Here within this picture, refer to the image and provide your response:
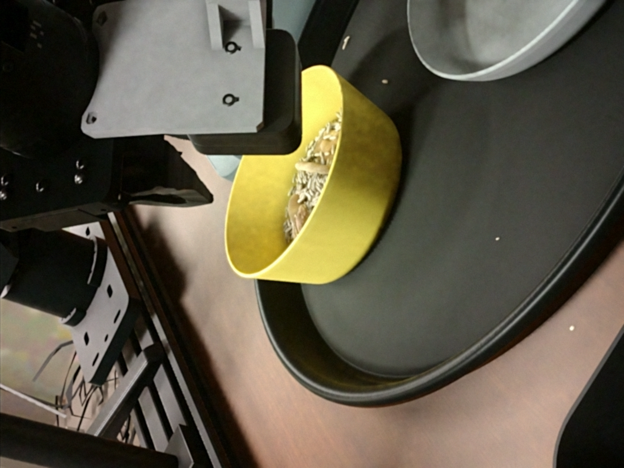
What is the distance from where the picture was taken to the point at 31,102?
0.433 metres

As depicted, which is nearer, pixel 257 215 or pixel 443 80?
pixel 443 80

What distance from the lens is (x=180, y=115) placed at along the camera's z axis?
0.435m

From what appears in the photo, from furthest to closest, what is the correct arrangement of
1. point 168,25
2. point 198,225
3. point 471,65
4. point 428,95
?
point 198,225
point 428,95
point 471,65
point 168,25

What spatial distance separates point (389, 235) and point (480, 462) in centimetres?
15.4

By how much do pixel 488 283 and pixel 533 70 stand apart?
103 mm

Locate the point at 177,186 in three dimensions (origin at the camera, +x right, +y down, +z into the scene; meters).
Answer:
(-0.054, -0.019, 0.489)

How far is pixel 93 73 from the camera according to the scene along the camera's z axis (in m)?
0.453

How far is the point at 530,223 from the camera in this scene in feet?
1.686

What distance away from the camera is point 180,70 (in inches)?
17.32

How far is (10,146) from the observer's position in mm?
456

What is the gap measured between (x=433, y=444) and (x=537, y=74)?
0.566ft

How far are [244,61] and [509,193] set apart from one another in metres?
0.155

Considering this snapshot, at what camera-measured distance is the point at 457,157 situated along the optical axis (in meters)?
0.584

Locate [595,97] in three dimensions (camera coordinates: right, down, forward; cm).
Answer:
(11.8, -5.7, 50.4)

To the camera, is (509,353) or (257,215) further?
(257,215)

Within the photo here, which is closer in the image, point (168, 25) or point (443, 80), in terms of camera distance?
point (168, 25)

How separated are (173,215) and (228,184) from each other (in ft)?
0.310

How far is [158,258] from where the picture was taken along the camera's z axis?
0.922 metres

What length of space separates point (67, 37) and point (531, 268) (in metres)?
0.209

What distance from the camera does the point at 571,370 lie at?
18.35 inches

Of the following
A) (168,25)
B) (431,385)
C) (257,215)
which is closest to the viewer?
(168,25)

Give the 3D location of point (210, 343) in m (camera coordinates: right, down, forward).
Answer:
(-0.065, 0.070, 0.778)
